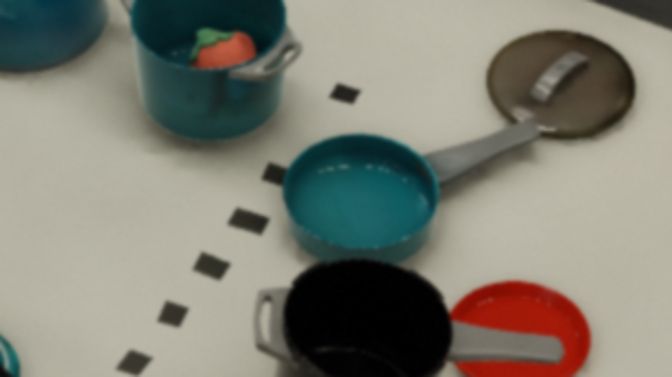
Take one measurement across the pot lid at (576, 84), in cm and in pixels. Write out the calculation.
Real span: about 11.4 cm
Edges: (486, 84), (637, 84)
Span in pixels = 637 - 486 = 151 px
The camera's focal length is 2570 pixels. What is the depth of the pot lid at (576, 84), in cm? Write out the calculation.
Depth = focal length * real span / span in pixels = 2570 * 11.4 / 151 = 194.0 cm
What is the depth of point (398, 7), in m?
1.98
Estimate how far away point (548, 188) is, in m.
1.87
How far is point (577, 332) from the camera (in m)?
1.79
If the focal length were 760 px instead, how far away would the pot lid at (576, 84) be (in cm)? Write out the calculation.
Depth = focal length * real span / span in pixels = 760 * 11.4 / 151 = 57.4 cm
